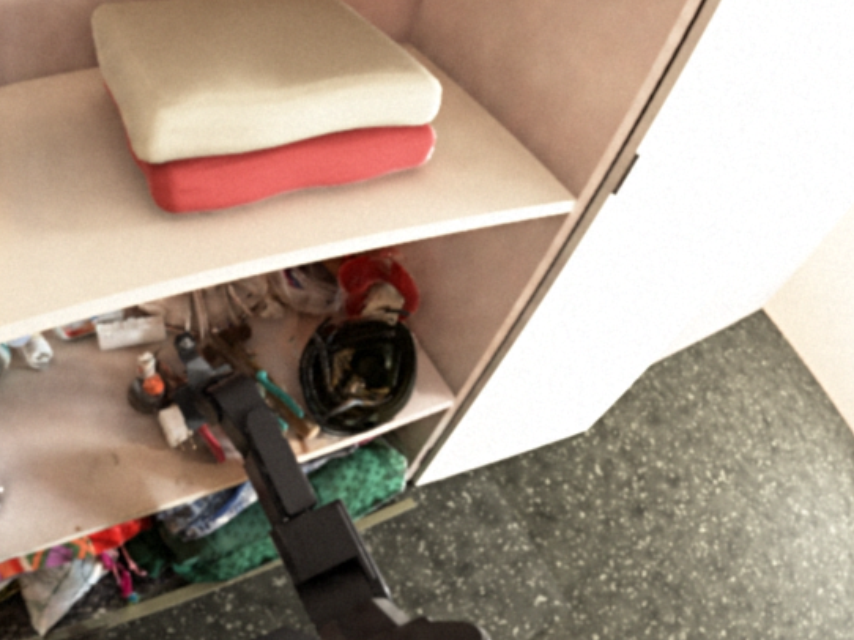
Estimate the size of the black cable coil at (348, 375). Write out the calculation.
Real size ≈ 21.8 cm
Opposite edges: (299, 381), (417, 367)
Apparent size = √((417 - 299)² + (381 - 367)²) = 119 px
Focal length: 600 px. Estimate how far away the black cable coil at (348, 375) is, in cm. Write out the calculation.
Depth = focal length · real size / apparent size = 600 · 21.8 / 119 = 109.9 cm
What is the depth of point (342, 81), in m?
0.544
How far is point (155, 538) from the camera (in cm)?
112.7
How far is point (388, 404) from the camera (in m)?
1.036
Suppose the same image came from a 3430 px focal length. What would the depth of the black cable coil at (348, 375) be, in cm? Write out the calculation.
Depth = focal length · real size / apparent size = 3430 · 21.8 / 119 = 628.4 cm
